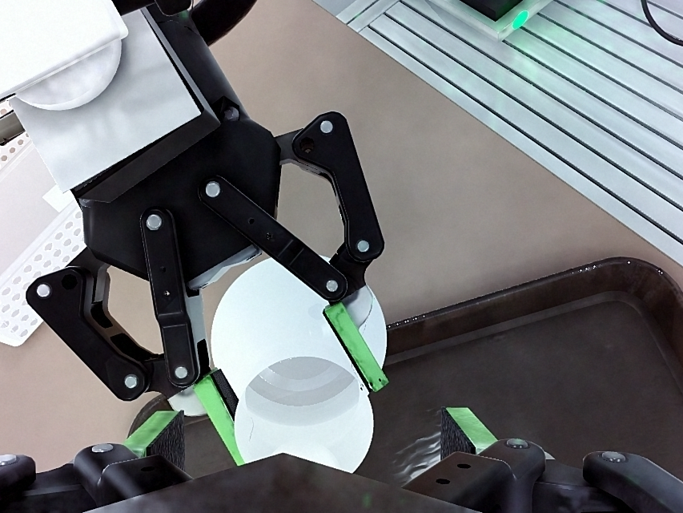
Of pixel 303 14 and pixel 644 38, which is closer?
pixel 303 14

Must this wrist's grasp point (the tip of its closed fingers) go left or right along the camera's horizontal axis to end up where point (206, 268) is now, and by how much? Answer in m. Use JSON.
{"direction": "left", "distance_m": 0.043}

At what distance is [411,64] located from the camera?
0.744 m

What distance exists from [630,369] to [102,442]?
0.391 meters

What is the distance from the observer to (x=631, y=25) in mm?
694

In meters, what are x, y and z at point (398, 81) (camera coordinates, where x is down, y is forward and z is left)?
(-0.167, 0.542, -0.054)

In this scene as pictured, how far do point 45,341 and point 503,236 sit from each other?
403 mm

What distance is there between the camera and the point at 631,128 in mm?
632

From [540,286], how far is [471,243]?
7.2 centimetres

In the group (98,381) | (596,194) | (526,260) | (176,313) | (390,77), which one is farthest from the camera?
(596,194)

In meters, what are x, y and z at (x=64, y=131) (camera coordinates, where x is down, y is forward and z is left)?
(-0.039, 0.174, 0.086)

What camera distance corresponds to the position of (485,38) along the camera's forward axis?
2.411ft

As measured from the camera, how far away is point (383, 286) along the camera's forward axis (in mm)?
450

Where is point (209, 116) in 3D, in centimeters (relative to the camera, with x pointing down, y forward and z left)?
(-4.6, 18.7, 4.4)

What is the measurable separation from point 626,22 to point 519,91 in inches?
6.21

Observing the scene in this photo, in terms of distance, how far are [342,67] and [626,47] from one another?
36.0 centimetres

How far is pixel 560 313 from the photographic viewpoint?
0.406 meters

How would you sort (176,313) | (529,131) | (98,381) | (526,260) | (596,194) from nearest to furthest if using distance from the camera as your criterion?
(176,313) < (526,260) < (98,381) < (596,194) < (529,131)

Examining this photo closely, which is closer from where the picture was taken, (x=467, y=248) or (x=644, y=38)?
(x=467, y=248)

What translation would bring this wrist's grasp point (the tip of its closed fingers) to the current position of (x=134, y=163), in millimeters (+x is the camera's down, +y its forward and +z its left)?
(-87, 1, 59)

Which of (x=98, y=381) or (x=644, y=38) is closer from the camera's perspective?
(x=98, y=381)

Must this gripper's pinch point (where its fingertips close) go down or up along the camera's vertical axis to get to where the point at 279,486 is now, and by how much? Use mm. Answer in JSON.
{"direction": "up", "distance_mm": 38}

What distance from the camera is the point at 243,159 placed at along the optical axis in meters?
0.217

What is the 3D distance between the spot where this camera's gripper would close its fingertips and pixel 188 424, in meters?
0.279

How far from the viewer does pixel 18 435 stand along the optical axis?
461mm

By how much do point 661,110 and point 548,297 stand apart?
0.364 metres

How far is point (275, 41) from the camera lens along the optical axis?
1.987 feet
